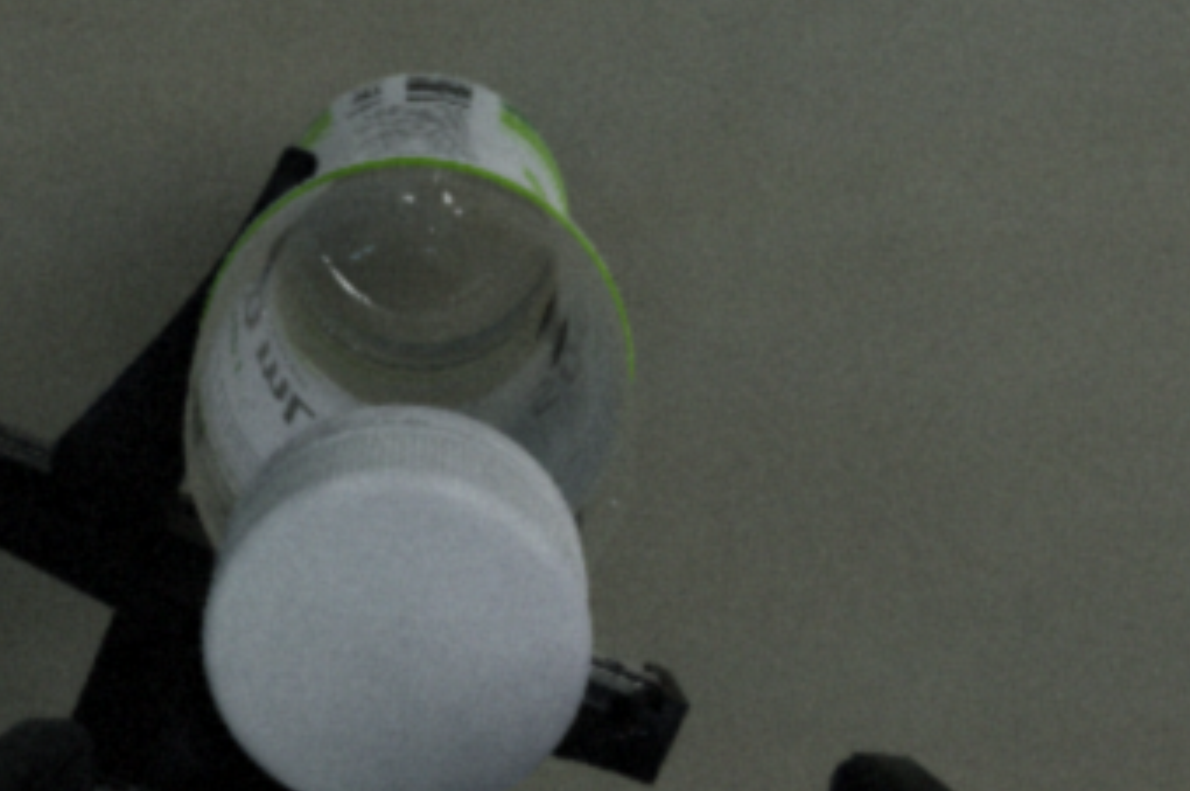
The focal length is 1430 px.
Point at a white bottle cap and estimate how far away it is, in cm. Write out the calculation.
Location: (470, 624)
Edge pixels: (203, 619), (590, 619)
Apparent span = 590 - 203 = 387 px
Real span ≈ 3.8 cm
Depth = focal length · real span / apparent span = 1430 · 3.8 / 387 = 14.0 cm
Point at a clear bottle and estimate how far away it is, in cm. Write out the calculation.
Location: (404, 197)
Edge pixels: (203, 314), (629, 327)
Apparent span = √((629 - 203)² + (327 - 314)²) = 426 px
Real span ≈ 6.0 cm
Depth = focal length · real span / apparent span = 1430 · 6.0 / 426 = 20.1 cm
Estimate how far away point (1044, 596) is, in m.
0.323
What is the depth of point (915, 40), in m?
0.338
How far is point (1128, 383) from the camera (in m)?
0.312
